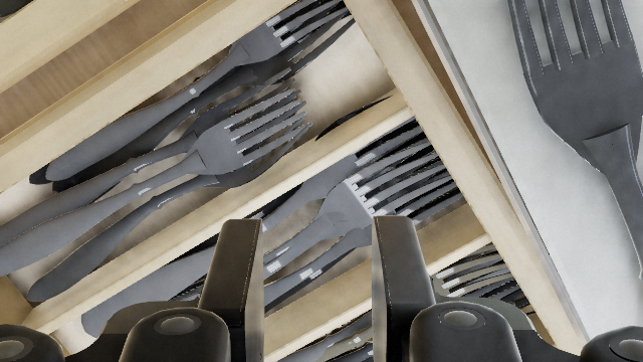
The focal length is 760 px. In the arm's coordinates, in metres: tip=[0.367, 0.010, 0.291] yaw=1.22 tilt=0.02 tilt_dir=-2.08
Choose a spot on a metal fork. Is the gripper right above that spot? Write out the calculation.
Metal fork: at (606, 88)
Spot straight below the gripper: (328, 60)
Error right in the image ≈ 0.058 m
Error up in the image ≈ 0.027 m (measured parallel to the ground, though from here the point appears below the landing spot)
Image right, in the arm's axes = (cos(yaw), sin(yaw)) = (cos(1.22), sin(1.22)) = (0.344, 0.939)
Image up, in the arm's axes = (-sin(yaw), cos(yaw)) = (-0.939, 0.344)
Move = error right * image right + error up * image up = 0.058 * (0.344, 0.939) + 0.027 * (-0.939, 0.344) = (-0.005, 0.064) m
Goal = tip + move = (0.367, 0.010) + (-0.005, 0.064) = (0.362, 0.074) m
Length of the move = sqrt((-0.005)^2 + 0.064^2) = 0.064 m
Lined up (within 0.02 m)? 0.064 >= 0.02, so no
